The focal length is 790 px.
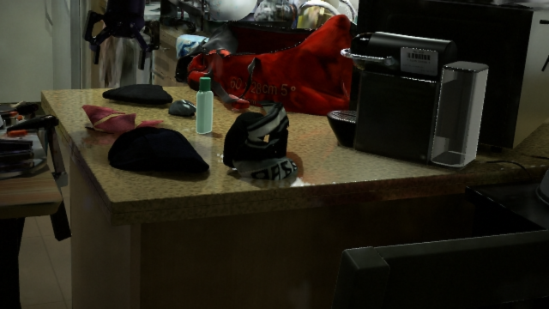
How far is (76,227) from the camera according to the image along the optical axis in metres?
1.95

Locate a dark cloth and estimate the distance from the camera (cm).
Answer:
[134,154], 136.3 cm

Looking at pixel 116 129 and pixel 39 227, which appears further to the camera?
pixel 39 227

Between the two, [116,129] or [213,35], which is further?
[213,35]

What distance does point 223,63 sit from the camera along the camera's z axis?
1930 mm

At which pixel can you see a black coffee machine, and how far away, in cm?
(412, 123), 149.0 cm

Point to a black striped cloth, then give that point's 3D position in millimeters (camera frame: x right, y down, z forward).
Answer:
(250, 152), at (-41, -4, 1355)

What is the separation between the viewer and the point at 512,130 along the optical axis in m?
1.55

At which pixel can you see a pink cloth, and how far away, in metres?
[119,124], 1.598 metres

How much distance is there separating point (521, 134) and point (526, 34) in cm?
22.4

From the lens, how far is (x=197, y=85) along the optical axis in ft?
6.68

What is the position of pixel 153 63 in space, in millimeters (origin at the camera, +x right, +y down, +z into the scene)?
(-520, -391, 3405)

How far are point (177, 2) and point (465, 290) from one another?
2.62 meters

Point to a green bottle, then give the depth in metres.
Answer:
(207,112), 1.629 metres

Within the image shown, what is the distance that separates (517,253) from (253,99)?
1270 millimetres

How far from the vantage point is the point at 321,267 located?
1.73m

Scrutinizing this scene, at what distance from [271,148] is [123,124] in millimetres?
375

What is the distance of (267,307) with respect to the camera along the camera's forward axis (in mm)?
1704

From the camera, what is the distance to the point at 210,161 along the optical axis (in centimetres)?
145.1

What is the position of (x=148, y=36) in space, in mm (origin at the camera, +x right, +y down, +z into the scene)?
(-537, -504, 3370)

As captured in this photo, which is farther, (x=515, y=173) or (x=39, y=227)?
(x=39, y=227)

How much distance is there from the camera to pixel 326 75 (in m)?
1.86

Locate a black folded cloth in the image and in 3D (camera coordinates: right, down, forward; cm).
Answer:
(132, 95), at (-33.2, -13.8, 184.6)
